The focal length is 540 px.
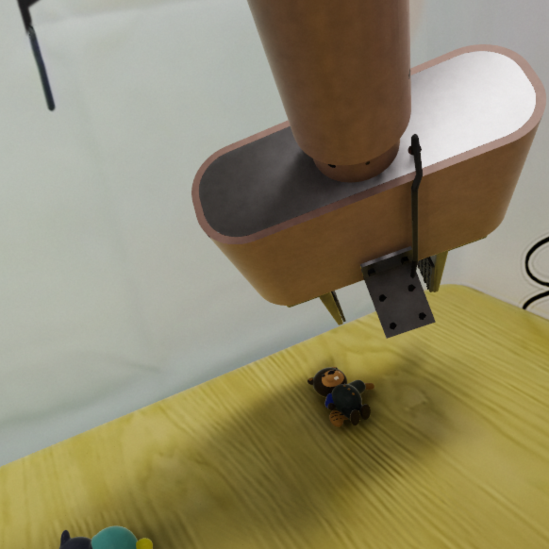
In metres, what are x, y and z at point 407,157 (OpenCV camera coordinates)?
(0.054, -0.048, 0.228)

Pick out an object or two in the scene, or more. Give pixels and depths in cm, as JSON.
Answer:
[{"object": "dark figurine", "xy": [327, 387], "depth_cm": 40.5}]

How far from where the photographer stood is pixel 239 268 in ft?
0.88

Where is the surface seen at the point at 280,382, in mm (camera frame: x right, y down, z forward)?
(4, 88, 441)

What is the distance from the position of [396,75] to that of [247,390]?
1.018 feet

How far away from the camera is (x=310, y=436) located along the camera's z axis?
381 mm

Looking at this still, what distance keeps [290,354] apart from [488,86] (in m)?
0.30

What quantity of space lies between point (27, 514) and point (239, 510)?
0.462 feet

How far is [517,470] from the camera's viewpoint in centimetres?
33.7

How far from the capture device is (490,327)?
480 mm

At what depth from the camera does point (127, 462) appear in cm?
37.5

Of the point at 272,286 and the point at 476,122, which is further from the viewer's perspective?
the point at 272,286

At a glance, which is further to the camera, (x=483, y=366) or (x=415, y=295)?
(x=483, y=366)

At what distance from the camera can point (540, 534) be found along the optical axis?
297 millimetres

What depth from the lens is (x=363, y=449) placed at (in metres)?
0.36

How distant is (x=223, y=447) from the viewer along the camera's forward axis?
379 mm

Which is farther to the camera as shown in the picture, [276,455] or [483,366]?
[483,366]

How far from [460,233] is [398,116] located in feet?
0.37
